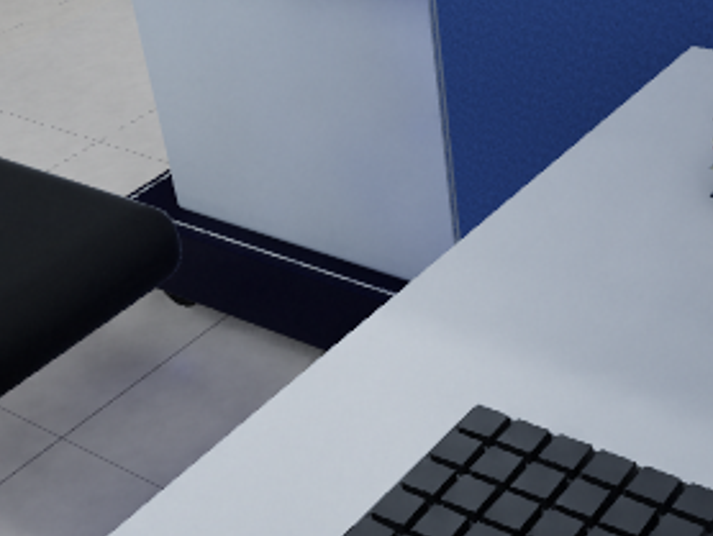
est. distance the spot at (201, 88) to the spot at (375, 285) (m):
0.3
larger camera distance the spot at (75, 314) or the spot at (201, 88):
spot at (201, 88)
the spot at (375, 285) camera distance (m):
1.7
Euclidean the spot at (378, 88)–the spot at (75, 314) (m):
0.5
the spot at (360, 242) depth (m):
1.7
the spot at (652, 239) camera depth (m):
0.7
range the spot at (327, 144) to the spot at (652, 239) (m):
1.0
